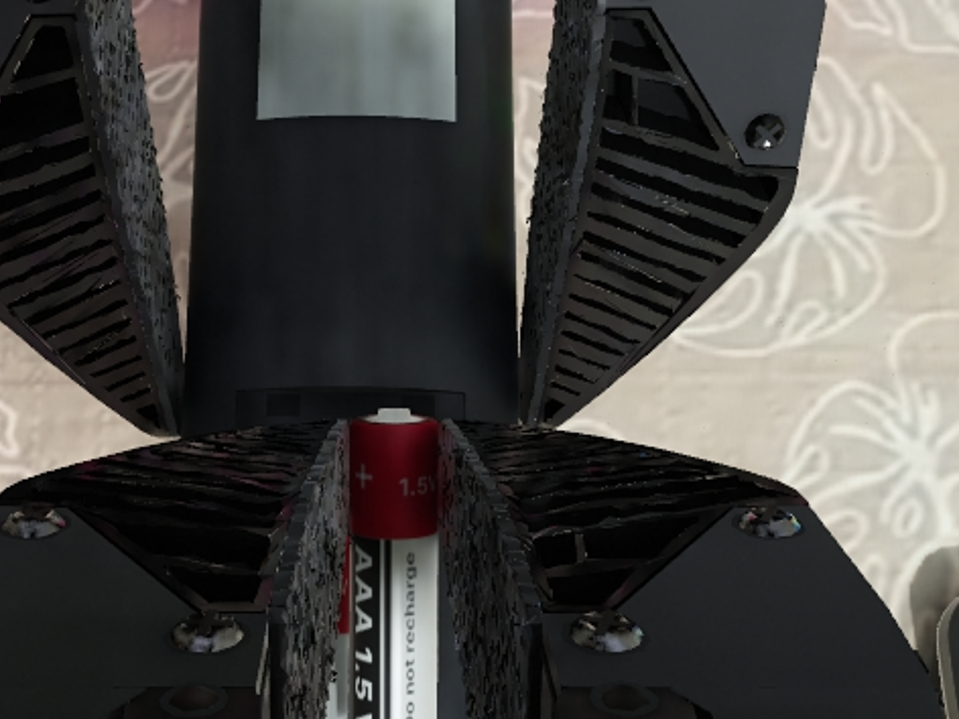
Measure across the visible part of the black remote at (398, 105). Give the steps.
Physical size ≈ 4.7 cm
Edges: (195, 109), (513, 104)
Size in pixels = √((513 - 195)² + (109 - 104)²) = 318 px
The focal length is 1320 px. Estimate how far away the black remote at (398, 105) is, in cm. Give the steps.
Distance = focal length × physical size / size in pixels = 1320 × 4.7 / 318 = 19.5 cm
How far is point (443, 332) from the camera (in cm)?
17.9
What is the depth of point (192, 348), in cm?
18.4
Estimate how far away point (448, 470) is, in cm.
14.3
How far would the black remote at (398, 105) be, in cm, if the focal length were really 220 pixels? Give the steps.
Distance = focal length × physical size / size in pixels = 220 × 4.7 / 318 = 3.3 cm
